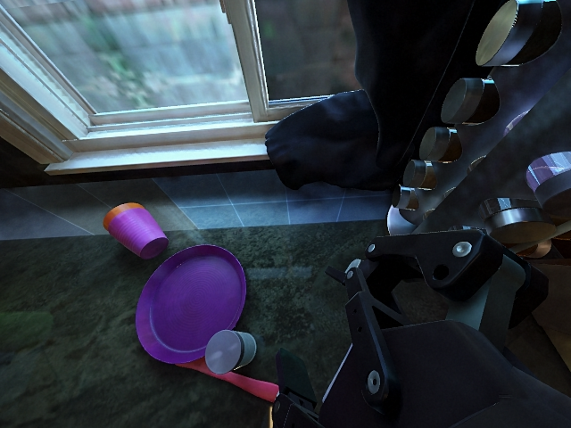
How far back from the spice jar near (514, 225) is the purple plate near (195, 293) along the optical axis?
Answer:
Estimated 17.4cm.
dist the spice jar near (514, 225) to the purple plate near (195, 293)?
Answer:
Straight line: 42.9cm.
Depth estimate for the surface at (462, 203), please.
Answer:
Approximately 22.9cm.
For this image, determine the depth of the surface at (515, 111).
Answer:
Roughly 18.8cm from the viewpoint.
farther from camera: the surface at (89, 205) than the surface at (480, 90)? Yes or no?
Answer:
yes
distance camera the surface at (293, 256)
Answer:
The surface at (293, 256) sits about 38.1cm away.
